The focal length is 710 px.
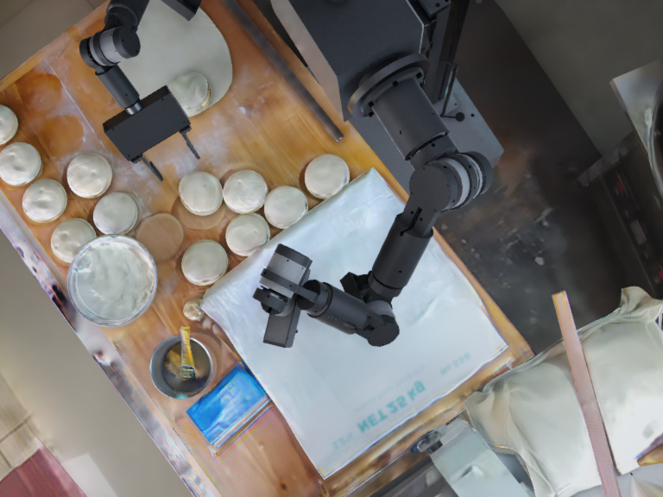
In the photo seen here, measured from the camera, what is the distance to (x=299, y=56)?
8.225 ft

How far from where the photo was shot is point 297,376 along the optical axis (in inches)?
60.81

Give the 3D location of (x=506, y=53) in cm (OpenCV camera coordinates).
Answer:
(60.3, -67.5, 245.9)

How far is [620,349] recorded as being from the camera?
4.777 ft

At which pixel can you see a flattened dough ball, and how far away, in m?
(120, 211), 1.625 m

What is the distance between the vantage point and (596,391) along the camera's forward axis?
143.4 centimetres

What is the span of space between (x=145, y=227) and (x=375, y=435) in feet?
2.300

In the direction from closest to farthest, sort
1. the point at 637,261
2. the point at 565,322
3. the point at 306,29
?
the point at 306,29
the point at 565,322
the point at 637,261

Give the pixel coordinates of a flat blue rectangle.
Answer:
(216, 419)

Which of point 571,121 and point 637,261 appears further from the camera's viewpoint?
point 571,121

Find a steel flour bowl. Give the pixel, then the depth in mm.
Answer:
[104,289], 1604 mm

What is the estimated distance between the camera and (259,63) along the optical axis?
1686 mm

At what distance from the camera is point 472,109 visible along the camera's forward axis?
212.2cm

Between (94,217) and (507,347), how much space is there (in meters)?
0.970

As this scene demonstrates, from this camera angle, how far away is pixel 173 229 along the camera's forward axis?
5.395 ft

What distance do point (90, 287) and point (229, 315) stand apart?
1.056ft

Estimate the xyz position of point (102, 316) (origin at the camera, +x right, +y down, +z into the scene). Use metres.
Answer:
(-0.507, 0.150, 1.576)

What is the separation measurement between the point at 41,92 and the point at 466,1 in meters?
1.016

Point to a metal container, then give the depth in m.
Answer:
(166, 353), 1.595 m

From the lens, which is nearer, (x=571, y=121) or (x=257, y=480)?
(x=257, y=480)

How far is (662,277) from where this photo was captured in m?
1.980
